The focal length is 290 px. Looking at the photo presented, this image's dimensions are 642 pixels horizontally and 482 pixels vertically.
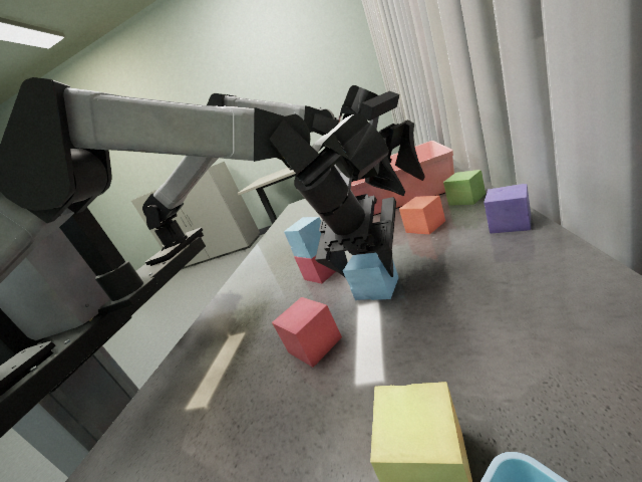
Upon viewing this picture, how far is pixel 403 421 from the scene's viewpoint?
0.215 meters

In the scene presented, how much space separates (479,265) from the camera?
17.51 inches

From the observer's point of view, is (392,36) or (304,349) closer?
(304,349)

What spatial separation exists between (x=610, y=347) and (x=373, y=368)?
0.226 m

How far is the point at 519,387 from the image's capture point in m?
0.267

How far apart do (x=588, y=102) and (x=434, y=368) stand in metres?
0.346

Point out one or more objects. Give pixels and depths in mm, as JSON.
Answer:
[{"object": "green block", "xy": [465, 182], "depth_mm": 630}, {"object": "purple block", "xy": [499, 212], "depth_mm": 489}, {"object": "orange block", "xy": [418, 218], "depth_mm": 595}]

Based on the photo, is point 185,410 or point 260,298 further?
point 260,298

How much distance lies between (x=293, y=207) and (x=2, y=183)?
1.062 meters

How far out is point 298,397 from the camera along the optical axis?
0.351m

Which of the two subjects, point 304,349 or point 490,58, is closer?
point 304,349

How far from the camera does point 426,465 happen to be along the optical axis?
0.614ft

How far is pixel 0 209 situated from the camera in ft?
0.966

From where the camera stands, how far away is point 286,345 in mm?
420

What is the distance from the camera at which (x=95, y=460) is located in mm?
384

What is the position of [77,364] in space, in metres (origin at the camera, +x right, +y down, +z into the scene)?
(-0.389, 0.197, 0.462)

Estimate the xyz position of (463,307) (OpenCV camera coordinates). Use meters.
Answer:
(0.188, 0.088, 0.380)

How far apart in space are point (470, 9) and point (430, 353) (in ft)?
2.009
